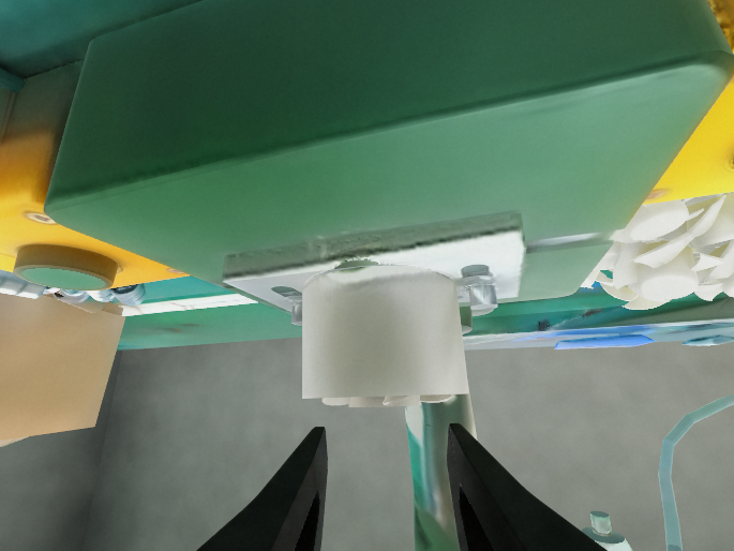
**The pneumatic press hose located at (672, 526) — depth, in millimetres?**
~238mm

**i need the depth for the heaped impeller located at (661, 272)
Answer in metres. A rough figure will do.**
~0.17m

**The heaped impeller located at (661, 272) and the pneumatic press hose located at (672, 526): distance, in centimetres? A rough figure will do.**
~19cm

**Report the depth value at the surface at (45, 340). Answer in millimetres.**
~360mm

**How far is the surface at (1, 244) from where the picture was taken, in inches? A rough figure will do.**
~5in

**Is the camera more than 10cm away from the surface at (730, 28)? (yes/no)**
No

